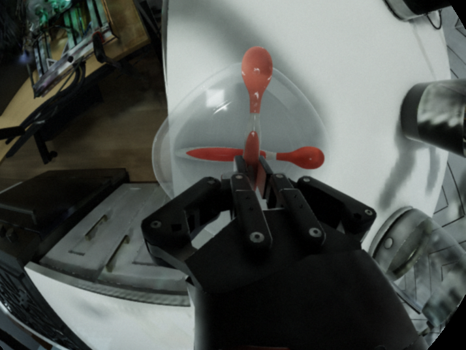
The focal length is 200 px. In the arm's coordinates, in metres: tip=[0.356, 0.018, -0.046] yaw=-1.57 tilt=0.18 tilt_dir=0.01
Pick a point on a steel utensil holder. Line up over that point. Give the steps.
Steel utensil holder: at (423, 109)
Where the gripper would land: (242, 156)
Gap right in the picture ≈ 0.270 m
Gap up in the picture ≈ 0.081 m
Picture right, in the arm's axes = (cos(yaw), sin(yaw)) = (cos(-1.57), sin(-1.57)) = (0.001, -1.000)
Picture up, in the arm's axes = (-sin(yaw), cos(yaw)) = (1.000, 0.001)
Move = gap right × picture right + gap up × picture up = 0.270 × (0.001, -1.000) + 0.081 × (1.000, 0.001) = (0.081, -0.270) m
Goal = tip + move = (0.356, 0.018) + (0.081, -0.270) = (0.437, -0.252) m
Distance to move = √(0.081² + (-0.270)²) = 0.282 m
Lined up to begin with (within 0.02 m)? 0.282 ≥ 0.02, so no
